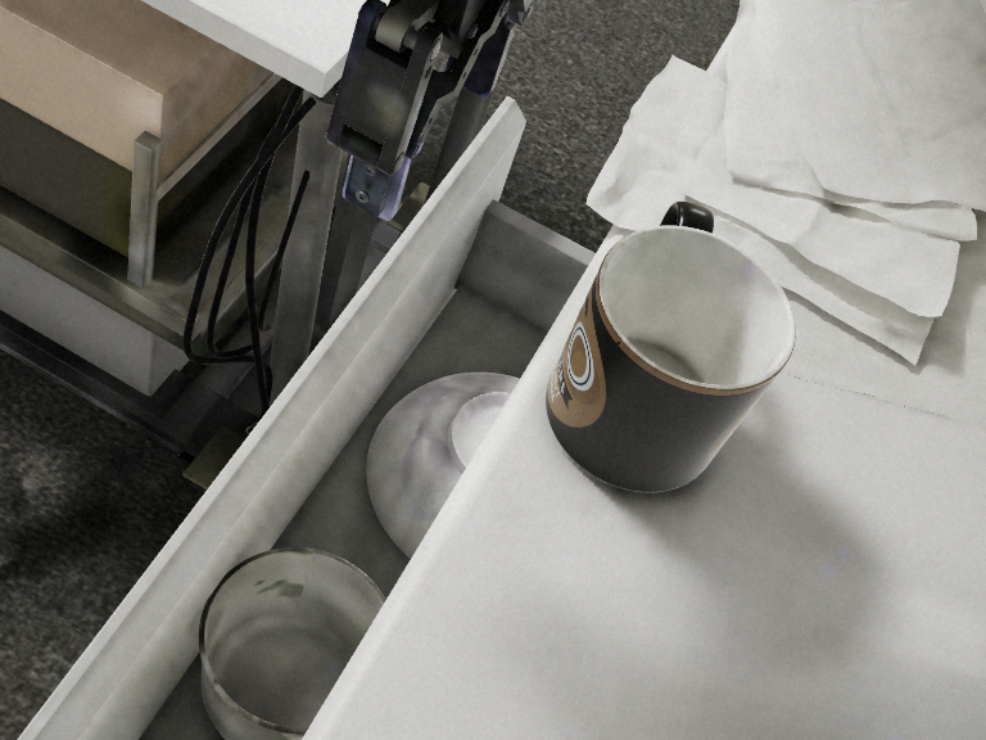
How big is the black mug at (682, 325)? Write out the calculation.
Physical span ≈ 12.4 cm
Edge pixels: (576, 463), (743, 249)
Apparent span = √((743 − 576)² + (463 − 249)²) = 271 px
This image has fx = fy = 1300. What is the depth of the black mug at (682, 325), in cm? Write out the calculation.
Depth = focal length × physical span ÷ apparent span = 1300 × 12.4 ÷ 271 = 59.5 cm
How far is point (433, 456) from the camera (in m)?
0.790
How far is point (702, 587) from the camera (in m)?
0.589
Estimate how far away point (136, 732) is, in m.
0.677
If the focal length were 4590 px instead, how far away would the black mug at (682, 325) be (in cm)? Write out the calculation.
Depth = focal length × physical span ÷ apparent span = 4590 × 12.4 ÷ 271 = 210.0 cm
